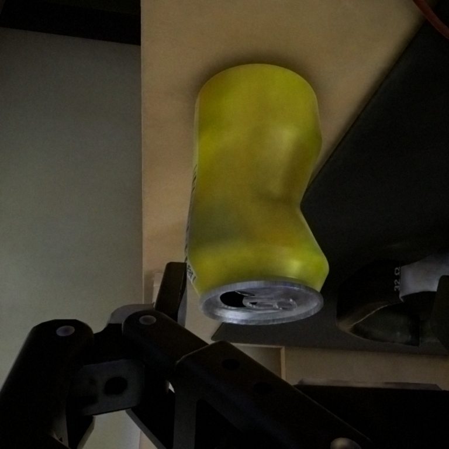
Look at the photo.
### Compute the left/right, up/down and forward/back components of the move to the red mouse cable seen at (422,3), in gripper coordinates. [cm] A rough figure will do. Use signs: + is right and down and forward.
6, -10, 6

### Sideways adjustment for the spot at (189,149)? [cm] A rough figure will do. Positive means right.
-5

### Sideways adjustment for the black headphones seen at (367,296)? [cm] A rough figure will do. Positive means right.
9

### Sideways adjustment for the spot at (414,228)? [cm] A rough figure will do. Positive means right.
13

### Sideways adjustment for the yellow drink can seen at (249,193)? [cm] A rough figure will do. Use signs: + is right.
-2

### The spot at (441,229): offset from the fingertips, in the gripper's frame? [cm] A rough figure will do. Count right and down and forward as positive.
16, 5, 21

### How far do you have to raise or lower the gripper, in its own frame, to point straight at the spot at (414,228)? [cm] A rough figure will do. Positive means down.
5

